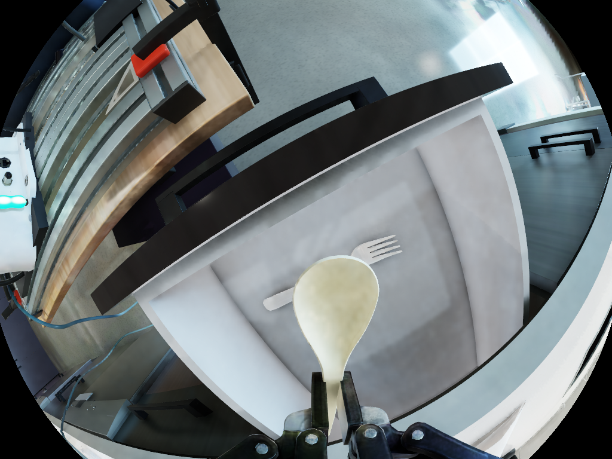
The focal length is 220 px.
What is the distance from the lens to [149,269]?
104mm

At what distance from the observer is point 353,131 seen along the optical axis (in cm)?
9.5

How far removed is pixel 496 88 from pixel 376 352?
33.9cm

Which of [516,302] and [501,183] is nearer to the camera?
[501,183]

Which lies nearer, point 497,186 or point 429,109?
point 429,109

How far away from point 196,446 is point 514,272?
0.425 m

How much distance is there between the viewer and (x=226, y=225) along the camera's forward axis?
3.98 inches

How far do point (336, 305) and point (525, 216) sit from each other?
14.86 inches

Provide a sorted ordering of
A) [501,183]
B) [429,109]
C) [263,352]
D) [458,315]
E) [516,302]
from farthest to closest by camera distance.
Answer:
[458,315] > [263,352] > [516,302] > [501,183] > [429,109]

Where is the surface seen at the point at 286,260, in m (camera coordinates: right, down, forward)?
(-0.023, 0.036, 0.255)

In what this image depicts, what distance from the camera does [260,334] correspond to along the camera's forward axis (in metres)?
0.271

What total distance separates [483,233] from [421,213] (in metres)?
0.084

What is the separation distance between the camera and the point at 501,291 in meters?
0.181

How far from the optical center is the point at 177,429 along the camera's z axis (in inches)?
7.66

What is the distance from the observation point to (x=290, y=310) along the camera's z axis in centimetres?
26.5

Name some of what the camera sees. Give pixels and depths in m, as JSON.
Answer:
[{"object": "white plastic fork", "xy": [361, 251], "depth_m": 0.251}, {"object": "cream spoon", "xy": [325, 290], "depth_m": 0.094}]

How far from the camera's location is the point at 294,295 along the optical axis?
0.088 meters

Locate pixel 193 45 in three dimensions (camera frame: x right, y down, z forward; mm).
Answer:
(-111, -182, 144)
